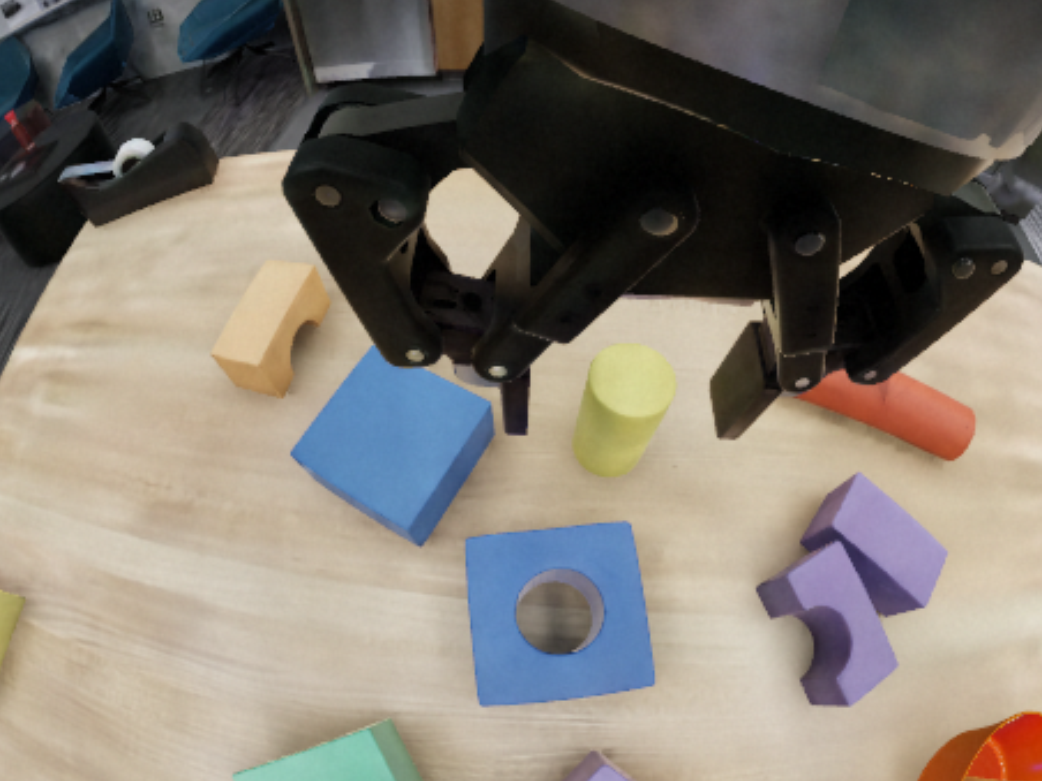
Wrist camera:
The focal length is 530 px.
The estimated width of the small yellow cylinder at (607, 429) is 1.4 in.
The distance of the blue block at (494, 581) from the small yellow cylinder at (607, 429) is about 3.2 in.
